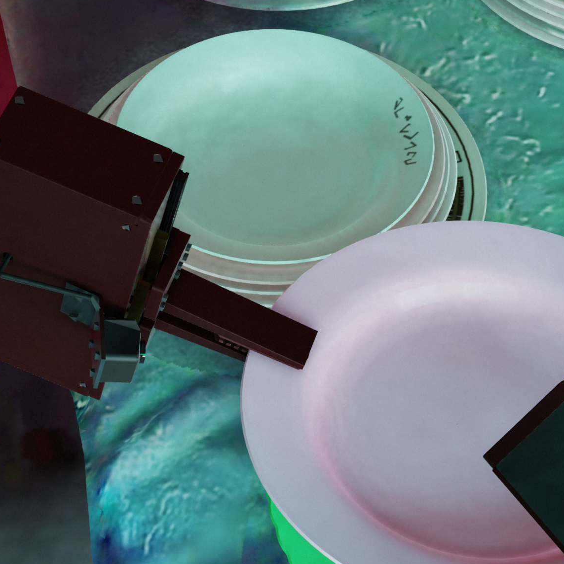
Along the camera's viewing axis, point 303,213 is 99.4 cm out.
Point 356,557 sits 74.9 cm from the camera.
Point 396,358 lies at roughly 85.2 cm from the camera.
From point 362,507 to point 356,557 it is 4.1 cm.
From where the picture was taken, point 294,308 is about 84.3 cm away.
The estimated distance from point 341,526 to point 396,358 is 11.9 cm.
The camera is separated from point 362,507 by 78.6 cm.
